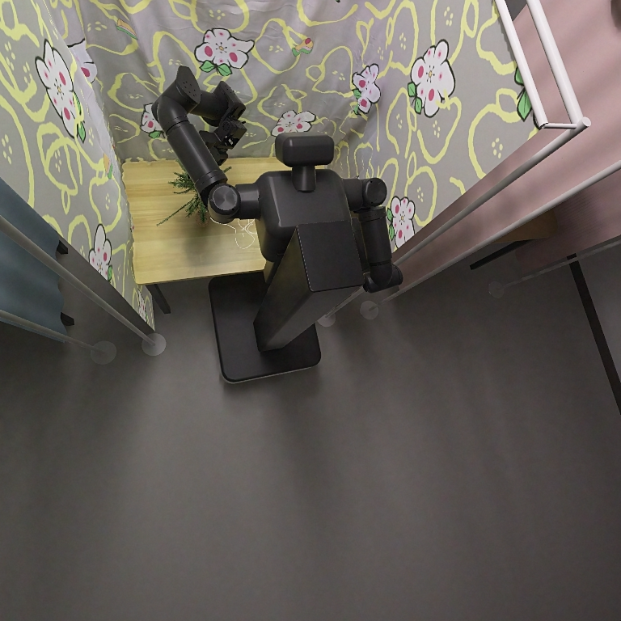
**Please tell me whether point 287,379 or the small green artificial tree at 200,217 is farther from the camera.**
point 287,379

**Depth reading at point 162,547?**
203 centimeters

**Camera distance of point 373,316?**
263 centimeters

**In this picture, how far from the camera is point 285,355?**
210 centimeters

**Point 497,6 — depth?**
80 centimeters

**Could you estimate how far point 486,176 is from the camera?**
150 centimeters

